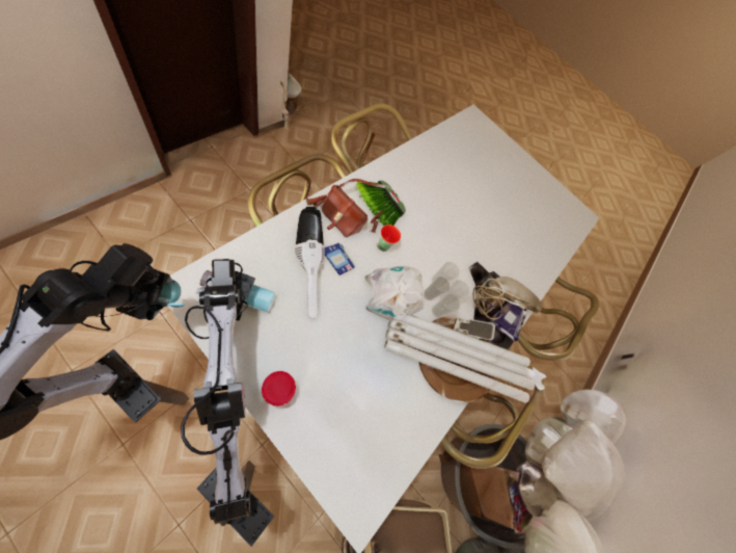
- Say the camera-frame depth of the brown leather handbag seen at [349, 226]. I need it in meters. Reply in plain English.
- The camera is 1.26 m from the brown leather handbag seen at [349, 226].
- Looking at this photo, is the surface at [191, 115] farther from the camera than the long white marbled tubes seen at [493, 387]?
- Yes.
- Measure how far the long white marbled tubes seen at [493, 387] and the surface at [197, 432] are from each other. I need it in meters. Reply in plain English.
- About 1.37 m apart.
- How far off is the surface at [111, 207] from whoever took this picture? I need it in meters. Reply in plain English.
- 1.80 m.
